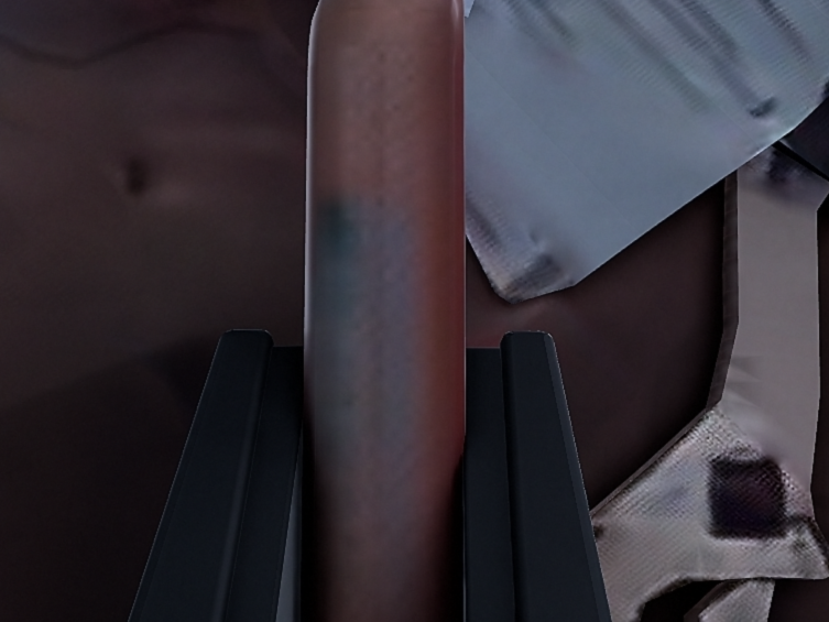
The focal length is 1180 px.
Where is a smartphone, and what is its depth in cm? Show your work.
Position in the image: (358, 196)
Opposite edges: (305, 293), (465, 295)
Size in pixels = sqrt((465 - 305)^2 + (295 - 293)^2) = 160 px
Actual size ≈ 1.2 cm
Distance = focal length * actual size / size in pixels = 1180 * 1.2 / 160 = 8.8 cm
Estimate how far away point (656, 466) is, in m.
0.246
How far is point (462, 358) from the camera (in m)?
0.085
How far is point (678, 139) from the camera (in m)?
0.269
